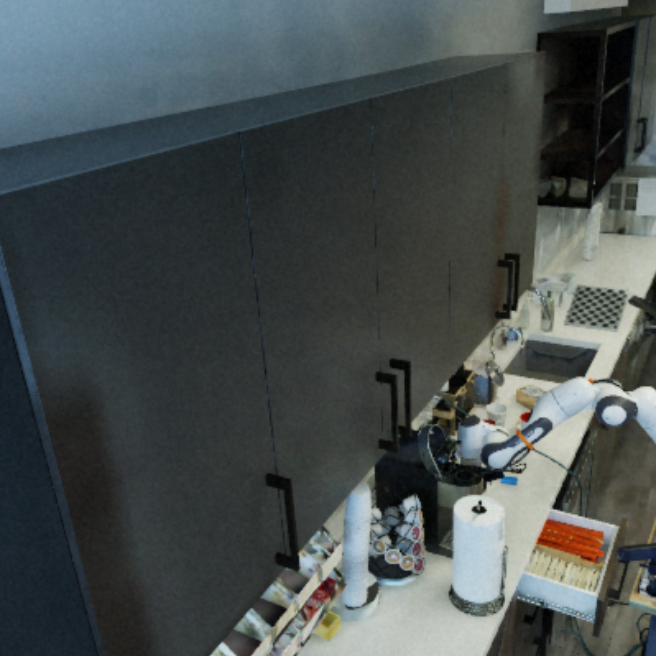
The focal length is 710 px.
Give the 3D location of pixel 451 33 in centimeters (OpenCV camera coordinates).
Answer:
(47.1, -112.5, 277.0)

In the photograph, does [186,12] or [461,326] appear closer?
[186,12]

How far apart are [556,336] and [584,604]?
1.877m

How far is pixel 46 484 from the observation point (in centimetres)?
92.8

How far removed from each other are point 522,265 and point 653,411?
30.38 inches

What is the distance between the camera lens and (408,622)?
2.089 m

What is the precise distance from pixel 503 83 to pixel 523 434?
111.2 cm

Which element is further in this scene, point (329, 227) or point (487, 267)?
point (487, 267)

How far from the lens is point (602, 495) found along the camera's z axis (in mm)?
3970

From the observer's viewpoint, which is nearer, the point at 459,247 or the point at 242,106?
the point at 242,106

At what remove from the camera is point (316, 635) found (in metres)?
2.061

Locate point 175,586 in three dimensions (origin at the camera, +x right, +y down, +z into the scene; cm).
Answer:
(-25.0, 42.3, 115.2)

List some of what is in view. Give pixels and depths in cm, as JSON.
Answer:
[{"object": "paper towel roll", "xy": [475, 584], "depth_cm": 206.2}, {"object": "chequered board", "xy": [612, 316], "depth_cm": 407.5}, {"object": "drawer", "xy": [576, 607], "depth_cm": 227.9}, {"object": "coffee pod holder", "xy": [387, 556], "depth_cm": 218.6}]

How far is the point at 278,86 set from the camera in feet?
6.000

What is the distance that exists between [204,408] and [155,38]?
77.7 centimetres

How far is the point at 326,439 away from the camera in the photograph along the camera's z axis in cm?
155.0

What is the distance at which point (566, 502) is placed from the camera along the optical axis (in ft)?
8.686

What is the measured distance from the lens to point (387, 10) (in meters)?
2.285
